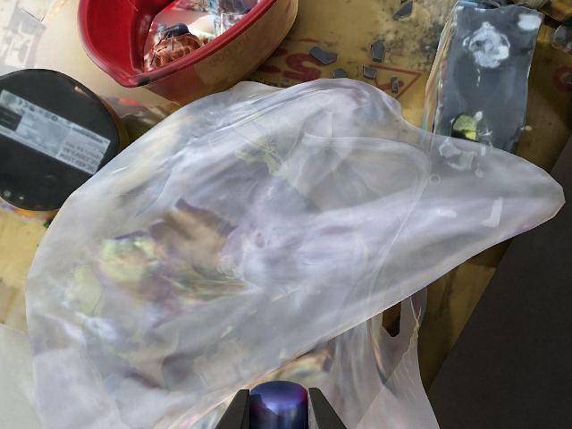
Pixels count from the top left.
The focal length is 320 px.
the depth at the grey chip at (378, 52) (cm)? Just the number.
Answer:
30.3
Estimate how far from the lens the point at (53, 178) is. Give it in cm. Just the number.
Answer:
28.9
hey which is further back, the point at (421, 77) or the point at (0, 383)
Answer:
point at (0, 383)
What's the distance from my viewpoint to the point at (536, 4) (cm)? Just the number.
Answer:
27.8
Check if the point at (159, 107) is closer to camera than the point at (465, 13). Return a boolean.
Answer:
false
